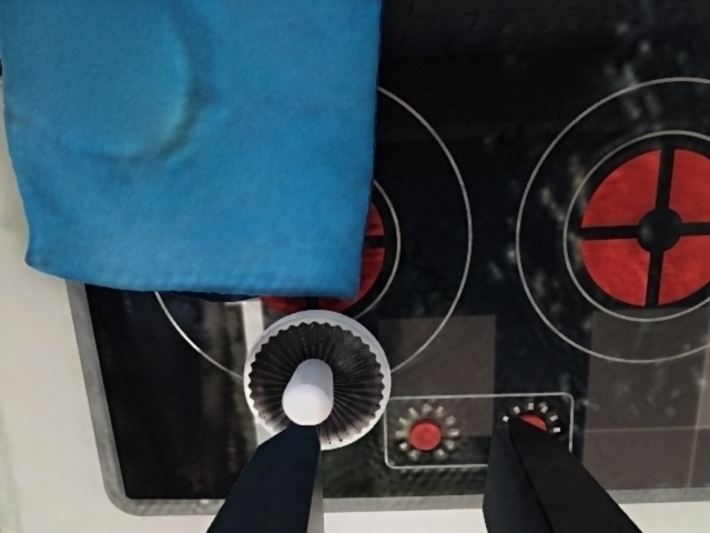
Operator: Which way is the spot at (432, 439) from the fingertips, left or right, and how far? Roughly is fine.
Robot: right by 2 cm
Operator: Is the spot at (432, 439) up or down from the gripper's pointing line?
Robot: down
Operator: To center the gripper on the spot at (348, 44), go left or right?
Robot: left
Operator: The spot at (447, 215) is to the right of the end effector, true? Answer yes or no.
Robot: yes
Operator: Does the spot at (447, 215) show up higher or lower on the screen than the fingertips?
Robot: higher
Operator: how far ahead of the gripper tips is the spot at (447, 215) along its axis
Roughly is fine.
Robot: 6 cm
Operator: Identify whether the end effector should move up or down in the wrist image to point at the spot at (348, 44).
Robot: up
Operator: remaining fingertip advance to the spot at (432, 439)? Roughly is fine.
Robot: 5 cm
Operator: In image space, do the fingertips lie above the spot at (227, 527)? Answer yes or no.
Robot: yes
